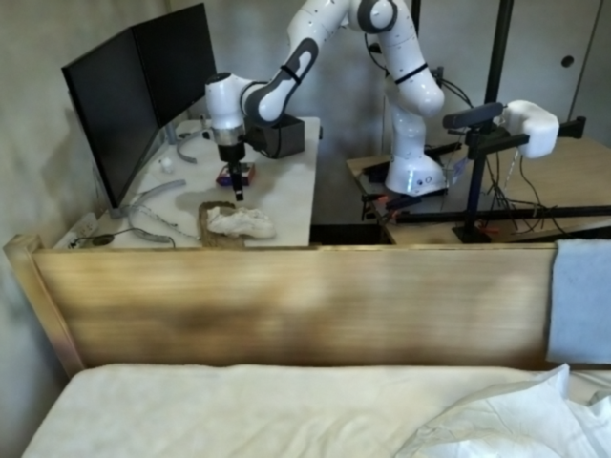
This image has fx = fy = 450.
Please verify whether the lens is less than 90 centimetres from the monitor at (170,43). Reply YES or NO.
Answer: NO
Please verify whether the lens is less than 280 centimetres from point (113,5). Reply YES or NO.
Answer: YES
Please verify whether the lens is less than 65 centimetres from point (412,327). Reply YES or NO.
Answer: NO
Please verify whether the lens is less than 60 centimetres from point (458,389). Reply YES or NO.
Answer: NO
